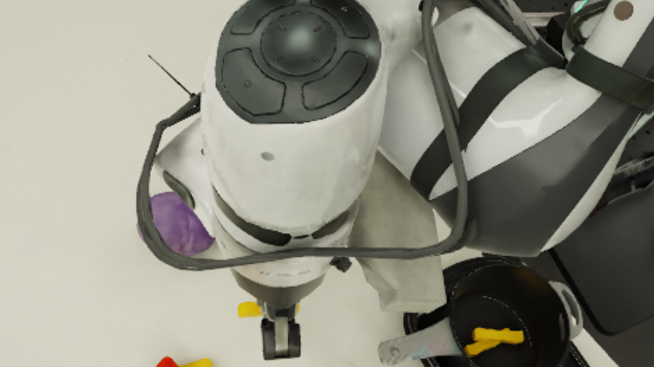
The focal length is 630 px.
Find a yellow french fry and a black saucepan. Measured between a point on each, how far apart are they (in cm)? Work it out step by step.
Yellow french fry: at (507, 338), depth ~ 64.4 cm
Black saucepan: at (547, 325), depth ~ 64.0 cm
Offset in the image plane ~ 4.3 cm
Depth offset = 64.4 - 64.0 = 0.4 cm
Total distance = sqrt(offset in the image plane**2 + depth offset**2) = sqrt(4.3**2 + 0.4**2) = 4.3 cm
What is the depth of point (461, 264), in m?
0.680
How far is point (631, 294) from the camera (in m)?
0.726
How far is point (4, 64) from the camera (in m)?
0.762
